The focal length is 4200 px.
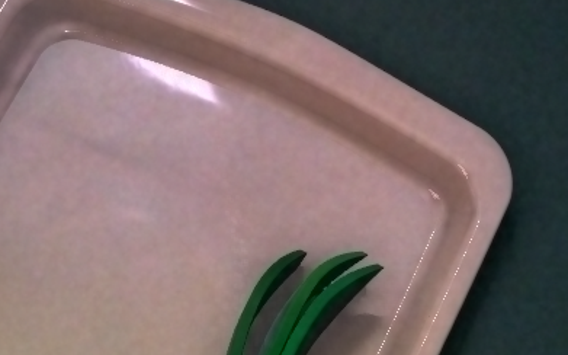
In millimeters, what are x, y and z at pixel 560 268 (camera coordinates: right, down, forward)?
(74, 24, 1126)

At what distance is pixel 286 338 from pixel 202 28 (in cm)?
9.8

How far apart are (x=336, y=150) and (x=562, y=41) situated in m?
0.071

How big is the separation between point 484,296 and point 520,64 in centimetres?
6.8

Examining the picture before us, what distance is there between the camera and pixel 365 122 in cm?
113.1

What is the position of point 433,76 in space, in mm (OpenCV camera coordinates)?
(41, -28, 1146)

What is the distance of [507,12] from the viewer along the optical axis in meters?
1.154

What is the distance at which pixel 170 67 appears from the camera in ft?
3.744

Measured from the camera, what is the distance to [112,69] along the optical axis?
3.741 feet

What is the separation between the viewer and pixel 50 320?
1.111 meters

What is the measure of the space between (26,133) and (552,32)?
147mm

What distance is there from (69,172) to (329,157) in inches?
2.76

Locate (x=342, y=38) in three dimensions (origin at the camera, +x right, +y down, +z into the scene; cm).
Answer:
(1.6, -3.8, 114.9)

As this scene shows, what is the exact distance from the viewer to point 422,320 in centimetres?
110.9

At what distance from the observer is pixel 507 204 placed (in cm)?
112.1

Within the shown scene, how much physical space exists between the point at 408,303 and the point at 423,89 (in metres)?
0.064

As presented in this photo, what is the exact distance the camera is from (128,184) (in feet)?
3.697

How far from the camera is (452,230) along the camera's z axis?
3.683 feet
